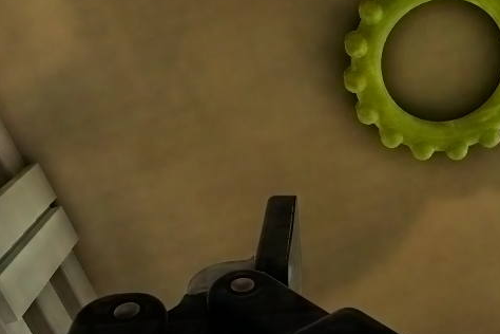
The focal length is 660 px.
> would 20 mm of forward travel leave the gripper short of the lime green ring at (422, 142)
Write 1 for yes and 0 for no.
1
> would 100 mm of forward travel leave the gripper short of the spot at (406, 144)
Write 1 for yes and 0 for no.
0
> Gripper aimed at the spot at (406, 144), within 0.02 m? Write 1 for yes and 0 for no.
1
